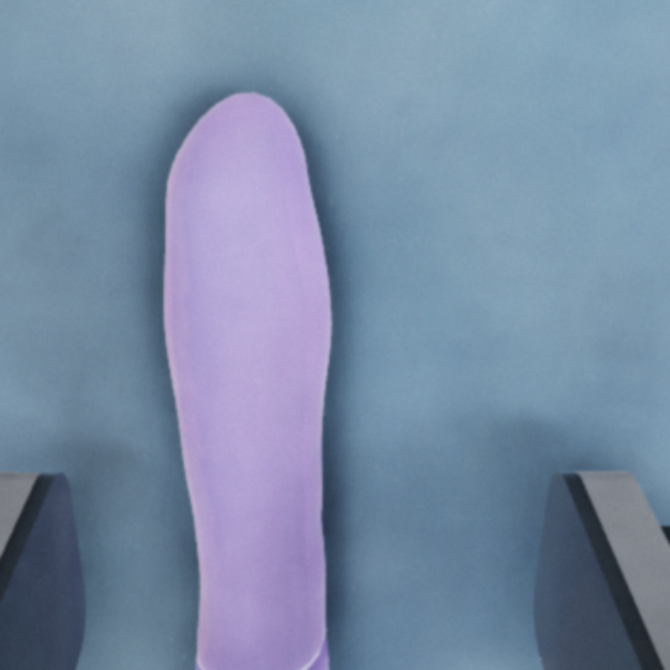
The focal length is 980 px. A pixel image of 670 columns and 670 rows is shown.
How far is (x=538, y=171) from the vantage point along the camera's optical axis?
0.09 metres

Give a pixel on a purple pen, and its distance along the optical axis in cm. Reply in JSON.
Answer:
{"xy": [226, 229], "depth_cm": 8.2}

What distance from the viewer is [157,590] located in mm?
116

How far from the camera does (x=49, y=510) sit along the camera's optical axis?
0.09 meters

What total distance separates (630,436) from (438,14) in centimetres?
5.0

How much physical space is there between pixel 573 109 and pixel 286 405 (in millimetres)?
38

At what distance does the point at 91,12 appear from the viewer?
0.281 ft

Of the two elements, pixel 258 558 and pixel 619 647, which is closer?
pixel 619 647

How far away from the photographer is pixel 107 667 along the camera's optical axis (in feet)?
0.40

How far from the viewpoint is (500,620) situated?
0.12 metres

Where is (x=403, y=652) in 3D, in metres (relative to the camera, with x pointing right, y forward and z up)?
(0.009, 0.122, -0.040)

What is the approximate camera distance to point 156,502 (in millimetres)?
110

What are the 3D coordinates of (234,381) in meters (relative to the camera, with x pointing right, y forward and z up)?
(-0.009, 0.088, -0.004)

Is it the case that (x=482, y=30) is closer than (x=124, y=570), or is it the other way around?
(x=482, y=30)

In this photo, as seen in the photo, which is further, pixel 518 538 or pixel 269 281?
pixel 518 538

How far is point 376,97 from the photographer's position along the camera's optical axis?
0.295 feet

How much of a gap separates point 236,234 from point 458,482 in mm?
44
